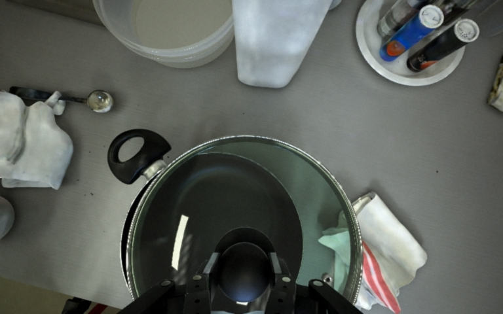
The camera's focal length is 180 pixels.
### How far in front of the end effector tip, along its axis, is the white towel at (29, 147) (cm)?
14.6

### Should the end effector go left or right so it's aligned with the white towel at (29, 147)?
left

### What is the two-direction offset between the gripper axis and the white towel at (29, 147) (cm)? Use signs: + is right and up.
(-39.3, 12.8)

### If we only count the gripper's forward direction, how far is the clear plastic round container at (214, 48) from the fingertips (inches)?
4.7

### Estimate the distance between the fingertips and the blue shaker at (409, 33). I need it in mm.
447

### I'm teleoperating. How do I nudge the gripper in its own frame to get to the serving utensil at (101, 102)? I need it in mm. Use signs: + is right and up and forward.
(-291, 222, 170)

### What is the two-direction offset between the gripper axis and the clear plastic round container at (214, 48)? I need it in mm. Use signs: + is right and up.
(-58, 298)

